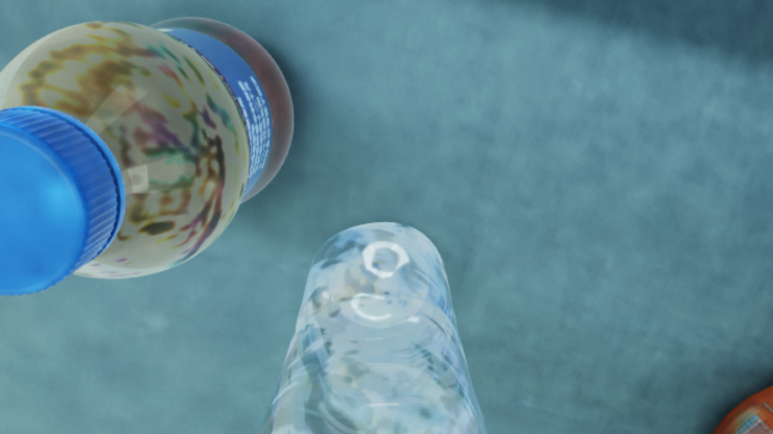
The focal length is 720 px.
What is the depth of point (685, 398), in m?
0.305
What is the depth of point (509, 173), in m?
0.275
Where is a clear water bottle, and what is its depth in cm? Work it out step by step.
Pixel: (357, 393)
Edges: (271, 397), (477, 401)
Size in pixels = sqrt((477 - 271)^2 + (401 - 397)^2) = 206 px
Actual size: about 4.5 cm
Distance = focal length * actual size / size in pixels = 720 * 4.5 / 206 = 15.7 cm
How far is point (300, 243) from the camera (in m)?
0.284
